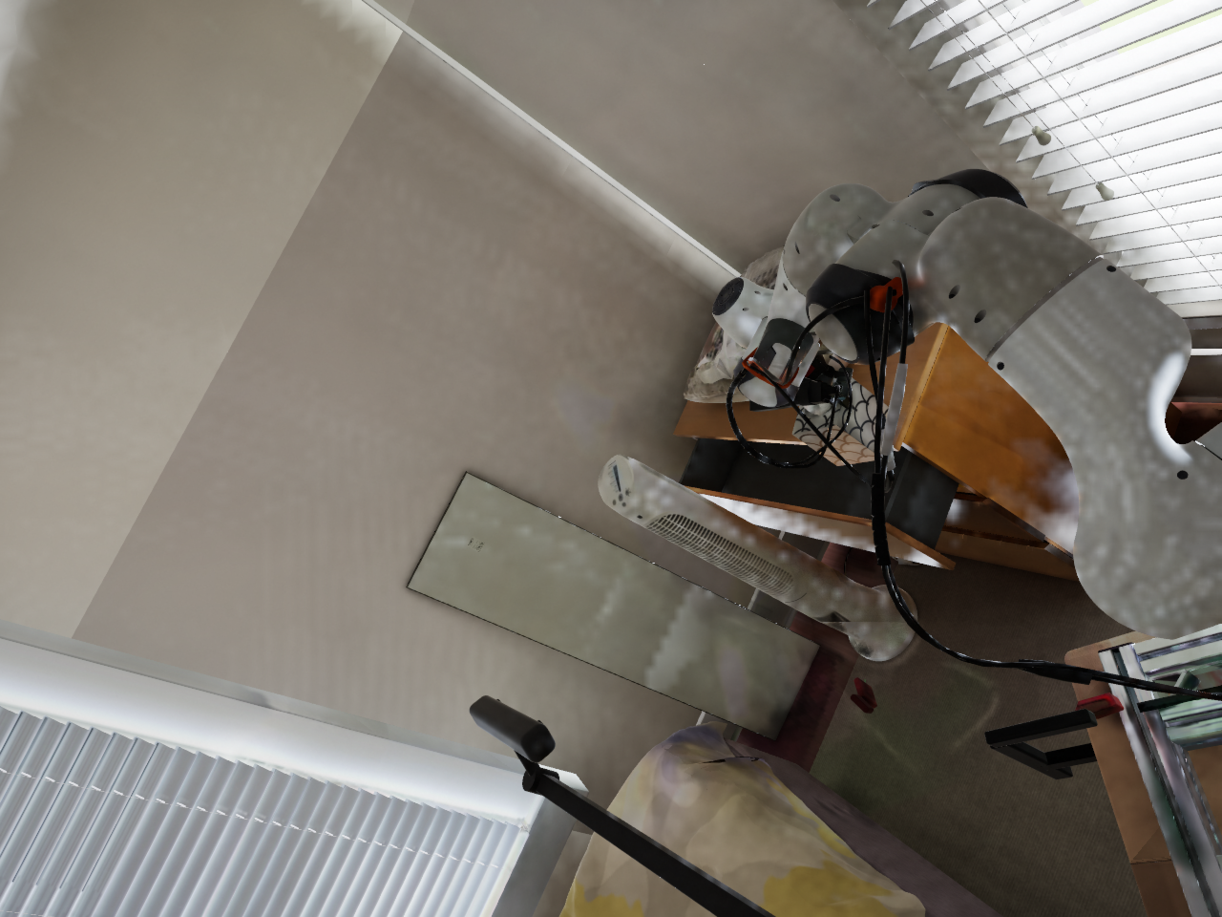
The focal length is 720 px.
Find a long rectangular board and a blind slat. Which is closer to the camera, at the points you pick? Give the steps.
Long rectangular board: at (740, 669), depth: about 225.7 cm
Blind slat: at (1103, 96), depth: about 96.0 cm
Comparison: 96.0 < 225.7
Closer to the camera: blind slat
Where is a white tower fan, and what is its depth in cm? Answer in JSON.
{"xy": [825, 601], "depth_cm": 200.5}
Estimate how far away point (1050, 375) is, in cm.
53.4
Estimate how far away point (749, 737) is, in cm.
241.9
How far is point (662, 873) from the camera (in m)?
0.563
